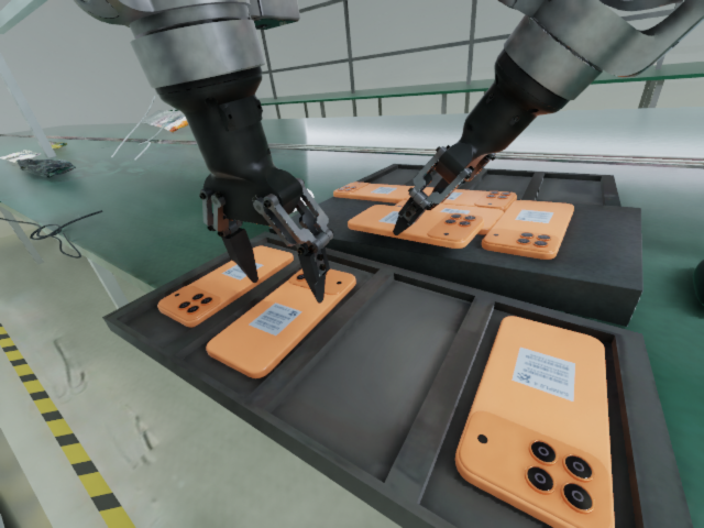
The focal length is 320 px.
how far away is the phone near (422, 232) from the camera in this shot
Reply in plain English.
Roughly 37.4 centimetres.
Work out how far the spot at pixel (497, 102) is from the camera's viewpoint. Reply in plain English.
Estimated at 27.5 centimetres.
camera to the spot at pixel (174, 153) distance pls
Reply in plain English.
About 147.8 centimetres from the camera.
